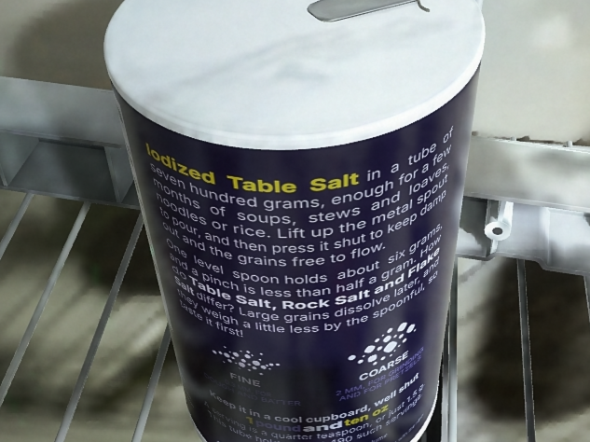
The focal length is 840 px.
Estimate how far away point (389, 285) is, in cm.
19.9
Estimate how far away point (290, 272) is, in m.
0.187
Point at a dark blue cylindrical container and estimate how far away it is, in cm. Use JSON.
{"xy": [323, 364], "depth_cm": 21.1}
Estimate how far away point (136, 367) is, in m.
0.598
